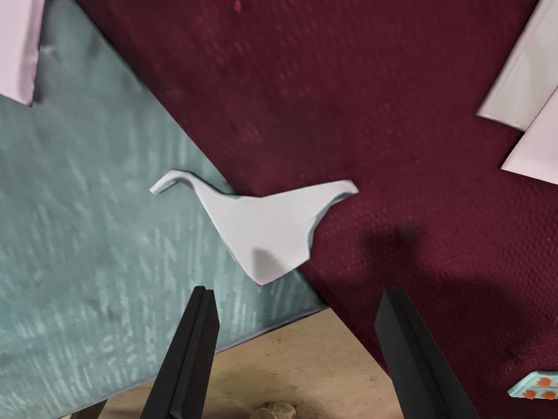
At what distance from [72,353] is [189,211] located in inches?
6.45

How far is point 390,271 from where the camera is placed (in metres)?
0.165

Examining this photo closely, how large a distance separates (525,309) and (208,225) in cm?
21.0

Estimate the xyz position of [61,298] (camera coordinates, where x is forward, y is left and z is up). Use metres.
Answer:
(0.176, 0.138, -0.056)

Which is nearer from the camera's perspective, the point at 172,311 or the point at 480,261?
the point at 480,261

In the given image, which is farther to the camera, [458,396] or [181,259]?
[181,259]

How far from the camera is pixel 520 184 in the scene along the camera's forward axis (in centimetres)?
13.5

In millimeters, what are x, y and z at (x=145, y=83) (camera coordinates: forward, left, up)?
(111, 53, 51)

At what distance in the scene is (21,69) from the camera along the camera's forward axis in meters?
0.104

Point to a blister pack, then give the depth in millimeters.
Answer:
(544, 381), 220 millimeters

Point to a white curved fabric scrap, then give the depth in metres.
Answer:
(241, 220), 0.143 metres

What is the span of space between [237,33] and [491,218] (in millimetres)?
151

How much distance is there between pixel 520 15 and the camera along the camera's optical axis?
10.0 cm

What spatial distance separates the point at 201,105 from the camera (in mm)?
116

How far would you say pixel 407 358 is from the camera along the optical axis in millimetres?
86

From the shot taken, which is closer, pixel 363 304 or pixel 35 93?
pixel 35 93

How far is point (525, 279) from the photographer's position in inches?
6.63

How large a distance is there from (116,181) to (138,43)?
6.3 cm

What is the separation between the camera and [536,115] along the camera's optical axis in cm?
11.5
